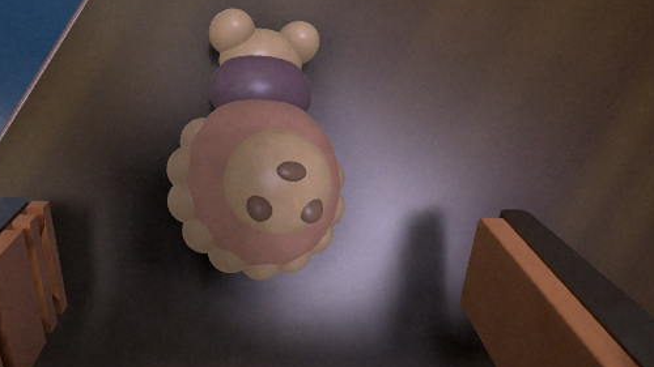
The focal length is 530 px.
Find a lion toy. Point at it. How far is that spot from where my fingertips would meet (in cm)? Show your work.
Where the fingertips would meet: pixel (269, 256), depth ≈ 7.3 cm
Lion toy: pixel (251, 180), depth ≈ 7.2 cm
Forward = object depth - fingertip depth = 7.2 - 7.3 = -0.1 cm
Right of the fingertips ≈ -0.2 cm
Down from the fingertips ≈ -1.0 cm
Distance = √(forward² + right² + down²) = √((-0.1)² + (-0.2)² + (-1.0)²) = 1.0 cm
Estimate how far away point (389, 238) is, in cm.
9.6
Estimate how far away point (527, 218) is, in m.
0.07
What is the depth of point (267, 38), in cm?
8.2
